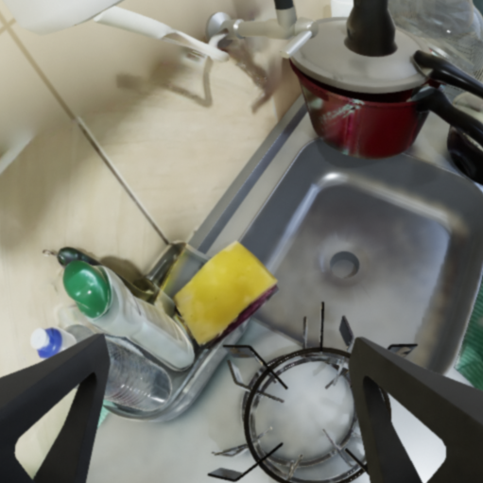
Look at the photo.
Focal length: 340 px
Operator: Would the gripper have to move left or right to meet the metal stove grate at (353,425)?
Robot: right
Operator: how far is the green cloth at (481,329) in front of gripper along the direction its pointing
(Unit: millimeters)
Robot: 204
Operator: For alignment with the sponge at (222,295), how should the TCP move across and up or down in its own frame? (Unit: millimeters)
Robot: left: 6; down: 133
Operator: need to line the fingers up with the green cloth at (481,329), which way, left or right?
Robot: right
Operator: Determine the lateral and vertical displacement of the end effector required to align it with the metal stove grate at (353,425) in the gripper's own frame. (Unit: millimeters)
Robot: right: 154; down: 257
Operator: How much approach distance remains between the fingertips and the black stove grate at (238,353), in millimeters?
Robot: 172
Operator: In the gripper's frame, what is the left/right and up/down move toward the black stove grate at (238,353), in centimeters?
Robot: right: 1.1; down: 14.9
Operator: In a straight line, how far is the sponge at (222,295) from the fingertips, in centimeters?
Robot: 29.2
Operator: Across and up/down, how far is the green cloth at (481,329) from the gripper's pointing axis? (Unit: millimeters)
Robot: right: 352; down: 163
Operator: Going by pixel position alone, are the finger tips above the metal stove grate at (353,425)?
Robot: yes
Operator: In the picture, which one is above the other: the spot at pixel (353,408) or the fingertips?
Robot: the fingertips
